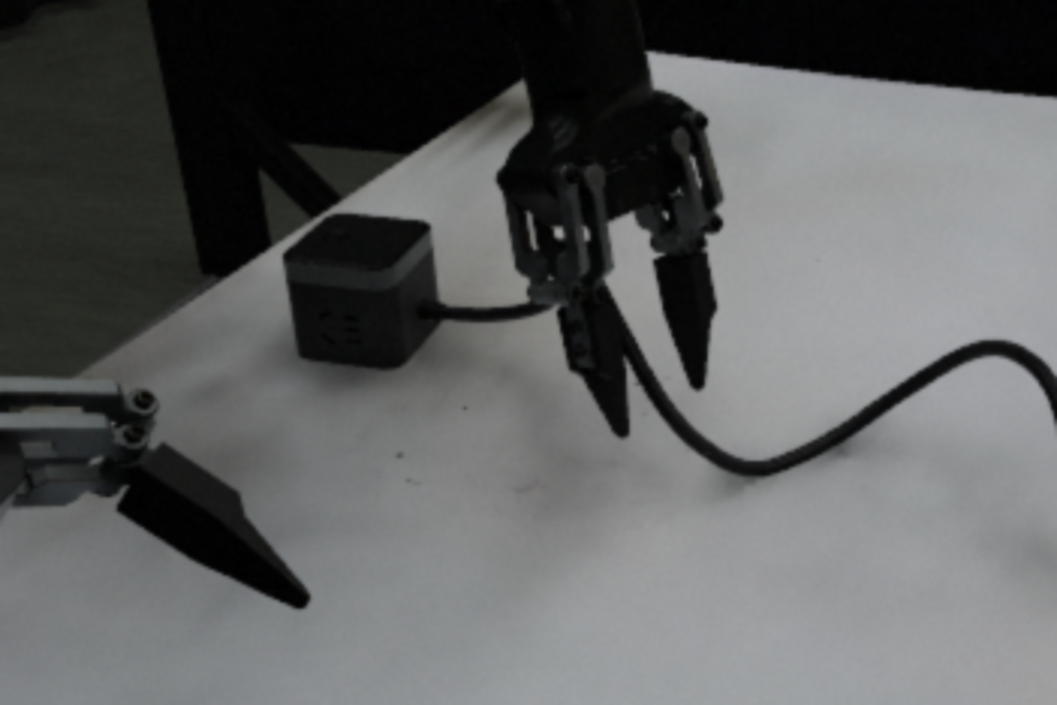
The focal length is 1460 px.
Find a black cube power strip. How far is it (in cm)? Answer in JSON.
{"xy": [359, 269], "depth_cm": 70.7}
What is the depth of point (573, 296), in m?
0.557
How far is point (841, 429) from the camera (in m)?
0.655
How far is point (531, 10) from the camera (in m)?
0.545
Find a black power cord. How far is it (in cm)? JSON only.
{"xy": [913, 387], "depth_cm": 64.9}
